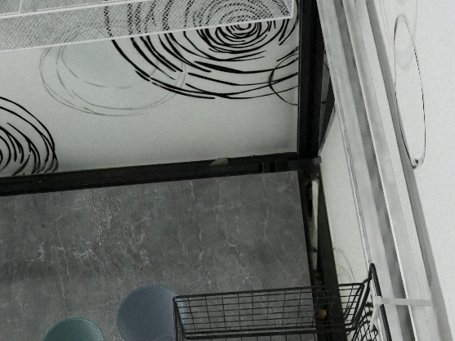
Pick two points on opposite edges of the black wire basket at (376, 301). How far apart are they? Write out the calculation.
Physical size ~ 16.8 cm
Edges: (172, 308), (384, 308)
Size in the image = 384 - 172 = 212 px
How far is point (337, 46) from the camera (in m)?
0.648
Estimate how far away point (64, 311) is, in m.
1.009
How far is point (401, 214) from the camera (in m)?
0.546
